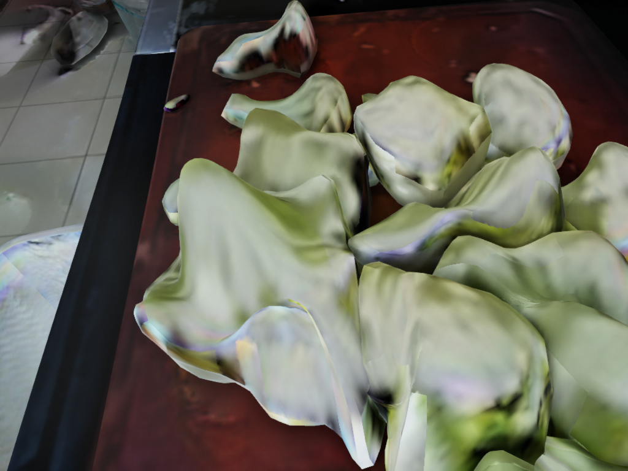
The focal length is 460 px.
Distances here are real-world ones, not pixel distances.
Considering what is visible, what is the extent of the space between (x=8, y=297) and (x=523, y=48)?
0.371 meters

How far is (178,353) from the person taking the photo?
139 mm

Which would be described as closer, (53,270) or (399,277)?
(399,277)

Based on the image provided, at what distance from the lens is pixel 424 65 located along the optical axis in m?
0.284

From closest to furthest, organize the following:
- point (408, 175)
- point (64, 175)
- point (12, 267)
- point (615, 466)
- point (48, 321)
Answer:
point (615, 466) < point (408, 175) < point (12, 267) < point (48, 321) < point (64, 175)

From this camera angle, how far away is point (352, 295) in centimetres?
14.3

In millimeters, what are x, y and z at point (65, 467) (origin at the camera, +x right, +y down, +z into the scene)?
(-92, 85, 170)

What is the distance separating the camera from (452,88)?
0.879ft

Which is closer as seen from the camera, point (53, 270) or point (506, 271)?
point (506, 271)

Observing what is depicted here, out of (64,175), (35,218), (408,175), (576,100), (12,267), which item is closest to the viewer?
(408,175)

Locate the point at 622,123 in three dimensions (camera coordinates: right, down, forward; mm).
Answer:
(161, -58, 242)

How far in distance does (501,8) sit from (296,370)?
299mm

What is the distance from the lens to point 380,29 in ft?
1.022

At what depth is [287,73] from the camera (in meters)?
0.286

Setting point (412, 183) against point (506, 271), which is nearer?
point (506, 271)

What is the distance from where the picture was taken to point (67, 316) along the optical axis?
0.688 ft

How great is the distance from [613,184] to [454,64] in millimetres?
151

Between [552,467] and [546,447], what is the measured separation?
0.014m

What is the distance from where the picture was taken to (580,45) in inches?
11.34

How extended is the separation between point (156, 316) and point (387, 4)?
0.329 m

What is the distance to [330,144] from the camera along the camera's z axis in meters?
0.171

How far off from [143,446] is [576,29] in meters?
0.338

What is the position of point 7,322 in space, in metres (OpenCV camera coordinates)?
(-0.201, 0.057, 0.304)
